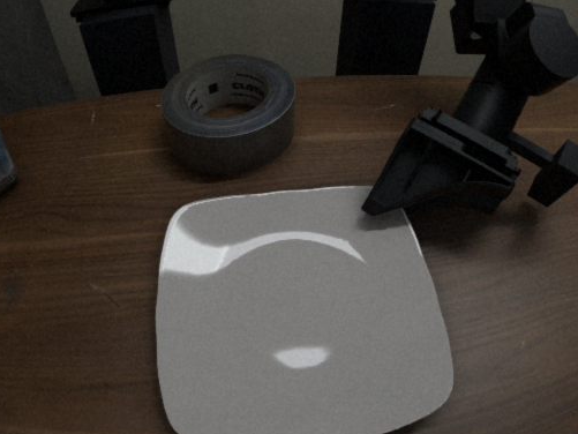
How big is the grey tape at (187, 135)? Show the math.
Actual size ≈ 12.8 cm
Opposite edges: (162, 114), (295, 114)
Size in the image = 295 - 162 = 133 px
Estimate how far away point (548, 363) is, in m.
0.29
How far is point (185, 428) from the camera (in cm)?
22.4
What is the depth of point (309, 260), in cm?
33.3
